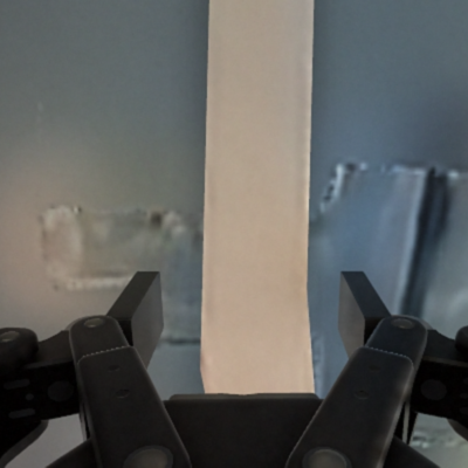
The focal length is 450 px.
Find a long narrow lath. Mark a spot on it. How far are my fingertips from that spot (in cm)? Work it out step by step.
Where the fingertips would meet: pixel (250, 294), depth ≈ 16.5 cm
Long narrow lath: pixel (255, 221), depth ≈ 15.1 cm
Ahead = object depth - fingertip depth = 15.1 - 16.5 = -1.4 cm
Right of the fingertips ≈ 0.2 cm
Down from the fingertips ≈ -2.7 cm
Total distance = √(ahead² + right² + down²) = √((-1.4)² + 0.2² + (-2.7)²) = 3.0 cm
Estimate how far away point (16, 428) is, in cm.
10.7
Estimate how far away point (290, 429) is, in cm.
7.8
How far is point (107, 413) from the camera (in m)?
0.073
